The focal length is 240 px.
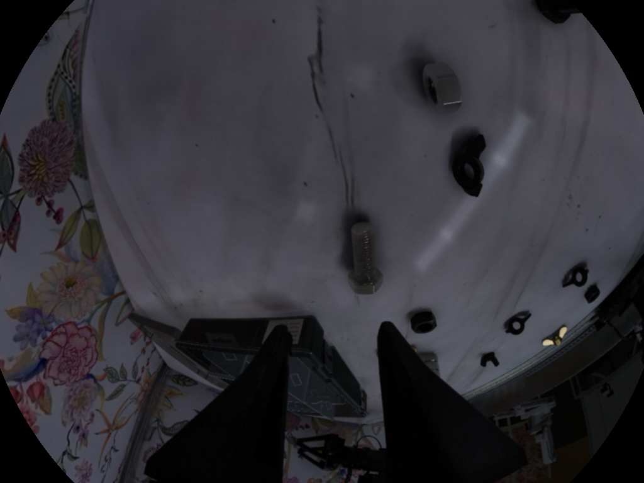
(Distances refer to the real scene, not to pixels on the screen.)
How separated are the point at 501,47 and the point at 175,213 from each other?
262 mm

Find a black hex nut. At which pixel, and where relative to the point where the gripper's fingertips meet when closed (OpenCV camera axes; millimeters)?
[421, 319], offset (89, 31, 104)

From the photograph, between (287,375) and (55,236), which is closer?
(287,375)

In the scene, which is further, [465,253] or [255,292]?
[255,292]

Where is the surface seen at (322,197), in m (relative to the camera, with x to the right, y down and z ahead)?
(0.001, -0.028, 0.152)

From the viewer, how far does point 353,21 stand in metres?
0.083

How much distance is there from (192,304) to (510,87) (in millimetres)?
370

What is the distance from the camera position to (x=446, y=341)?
0.803 ft

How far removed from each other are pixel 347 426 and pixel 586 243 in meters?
0.893

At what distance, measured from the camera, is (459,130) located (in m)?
0.110

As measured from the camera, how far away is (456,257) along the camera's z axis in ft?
0.545

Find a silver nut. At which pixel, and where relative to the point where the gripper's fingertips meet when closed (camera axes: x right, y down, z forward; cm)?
(437, 77), offset (4.5, -11.4, -2.2)

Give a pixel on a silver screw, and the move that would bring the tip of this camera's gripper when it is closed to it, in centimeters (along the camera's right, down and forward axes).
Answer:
[370,279], offset (2.9, -1.5, 6.6)

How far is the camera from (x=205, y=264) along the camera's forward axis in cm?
21.2

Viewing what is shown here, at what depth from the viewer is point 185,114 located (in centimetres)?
12.4

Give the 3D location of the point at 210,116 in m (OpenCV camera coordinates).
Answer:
(-0.070, -0.079, 0.124)

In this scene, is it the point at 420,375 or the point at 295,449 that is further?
the point at 295,449

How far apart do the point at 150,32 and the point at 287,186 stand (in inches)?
6.03

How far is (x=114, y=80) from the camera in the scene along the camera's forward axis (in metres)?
0.104

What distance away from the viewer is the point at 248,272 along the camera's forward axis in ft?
0.686

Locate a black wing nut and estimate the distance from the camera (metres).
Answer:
[477, 165], 0.104 metres
